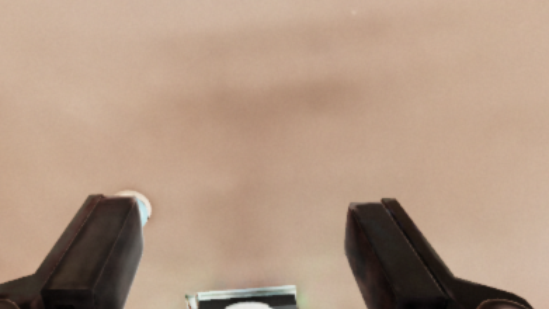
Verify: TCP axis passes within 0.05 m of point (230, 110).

No

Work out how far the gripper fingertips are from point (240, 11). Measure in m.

The separation between the fingertips and point (240, 11) measures 0.430 m.

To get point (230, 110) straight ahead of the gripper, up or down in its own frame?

In the gripper's own frame, the vertical direction toward point (230, 110) is down.

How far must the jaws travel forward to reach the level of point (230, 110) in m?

Moving straight along its axis, the tool tip reaches the level of point (230, 110) after 0.439 m.

